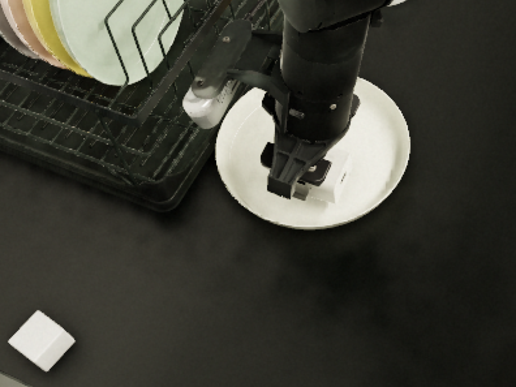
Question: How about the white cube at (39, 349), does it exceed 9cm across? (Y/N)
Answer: N

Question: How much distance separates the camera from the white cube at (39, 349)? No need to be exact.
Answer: I'd say 56cm.

